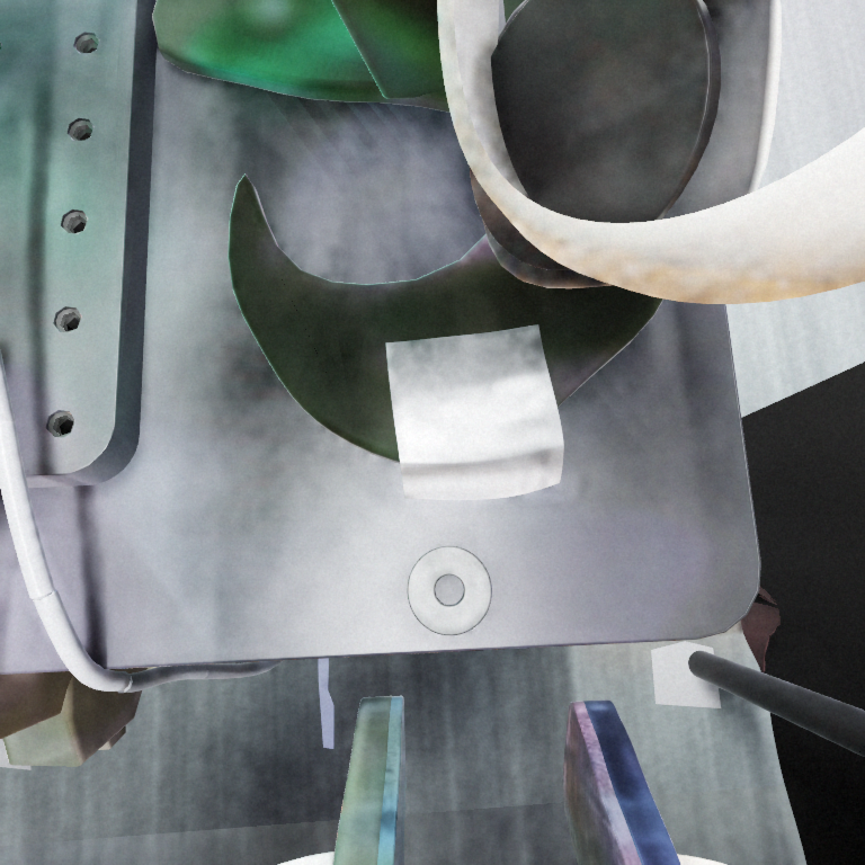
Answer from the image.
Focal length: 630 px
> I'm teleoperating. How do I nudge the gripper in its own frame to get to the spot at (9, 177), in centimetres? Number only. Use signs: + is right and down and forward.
(-11.5, -9.1, +8.7)
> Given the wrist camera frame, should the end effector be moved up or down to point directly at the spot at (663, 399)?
up
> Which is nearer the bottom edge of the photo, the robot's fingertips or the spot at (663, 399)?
the robot's fingertips
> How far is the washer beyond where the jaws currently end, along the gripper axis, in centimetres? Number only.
3.9
